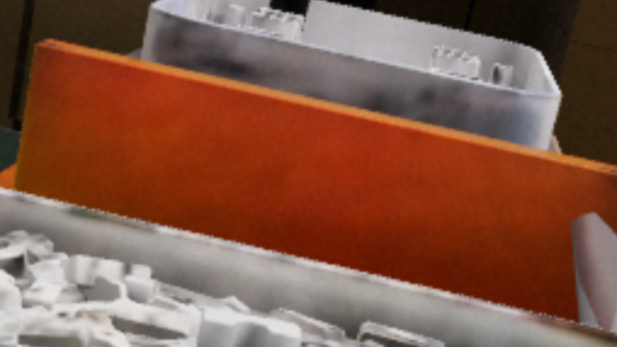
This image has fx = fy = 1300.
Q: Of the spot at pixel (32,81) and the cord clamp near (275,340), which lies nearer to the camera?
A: The cord clamp near (275,340)
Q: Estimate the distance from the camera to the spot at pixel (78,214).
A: Approximately 26.2 centimetres
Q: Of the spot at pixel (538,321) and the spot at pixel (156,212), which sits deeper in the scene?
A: The spot at pixel (156,212)
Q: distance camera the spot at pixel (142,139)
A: Approximately 29.1 centimetres
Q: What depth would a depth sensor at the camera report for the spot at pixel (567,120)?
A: Approximately 197.5 centimetres
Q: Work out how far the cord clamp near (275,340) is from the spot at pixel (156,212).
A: Approximately 8.5 centimetres
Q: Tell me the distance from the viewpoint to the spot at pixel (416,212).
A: Approximately 28.8 centimetres
